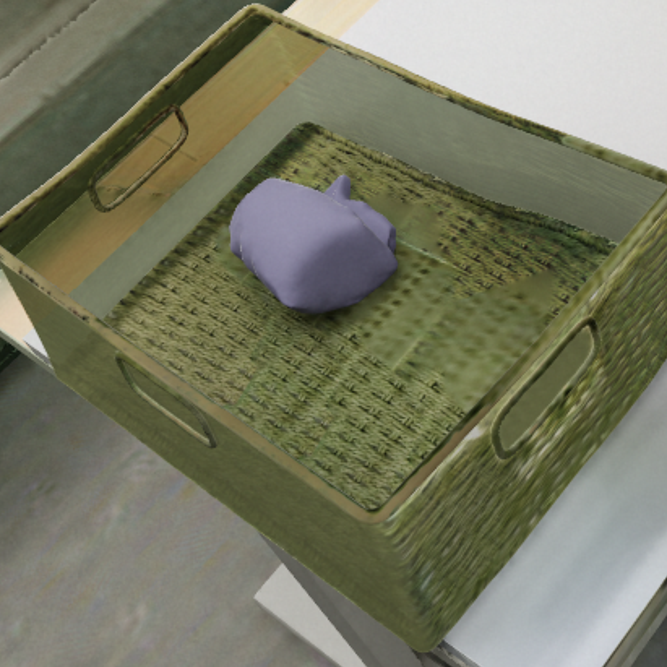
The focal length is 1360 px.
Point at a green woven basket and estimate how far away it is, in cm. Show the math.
Pixel: (576, 253)
Edges: (186, 478), (475, 100)
Size in the image = √((475 - 186)² + (478 - 100)²) = 476 px
Actual size ≈ 28.8 cm
Depth = focal length × actual size / size in the image = 1360 × 28.8 / 476 = 82.3 cm
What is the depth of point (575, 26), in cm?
104.0
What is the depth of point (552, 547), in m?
0.75
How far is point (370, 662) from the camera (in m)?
1.29
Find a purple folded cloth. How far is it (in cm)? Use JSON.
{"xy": [281, 237], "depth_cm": 87.3}
